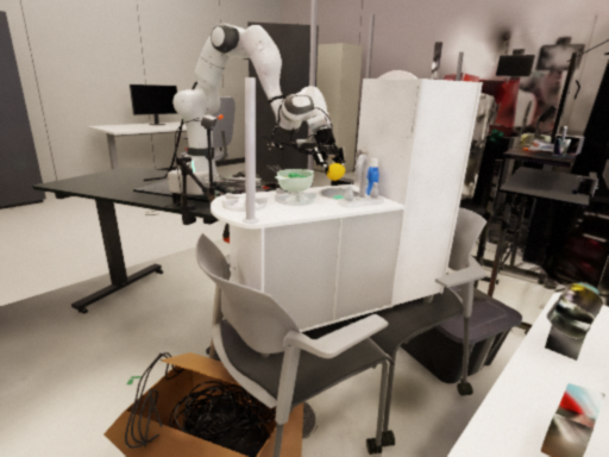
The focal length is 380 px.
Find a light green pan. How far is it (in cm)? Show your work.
Location: (283, 181)
Endpoints: (278, 180), (312, 180)
Size in pixels = 312 - 278 = 34 px
Physical size ≈ 11.0 cm
Distance = focal length · physical size / size in pixels = 380 · 11.0 / 34 = 122.9 cm
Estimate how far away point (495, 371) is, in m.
1.792
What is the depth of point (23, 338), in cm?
192.6
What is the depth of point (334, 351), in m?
0.902
